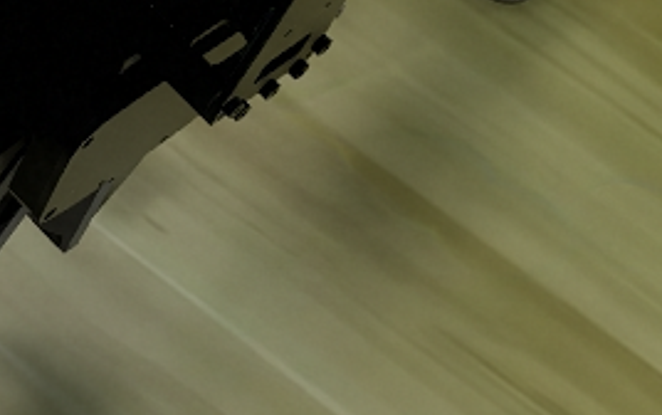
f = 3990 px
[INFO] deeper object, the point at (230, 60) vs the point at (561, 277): the point at (561, 277)
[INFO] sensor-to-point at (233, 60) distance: 3 ft
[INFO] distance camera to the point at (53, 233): 4 ft
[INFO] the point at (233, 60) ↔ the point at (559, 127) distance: 1 ft
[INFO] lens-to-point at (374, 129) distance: 4 ft
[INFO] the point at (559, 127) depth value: 4 ft
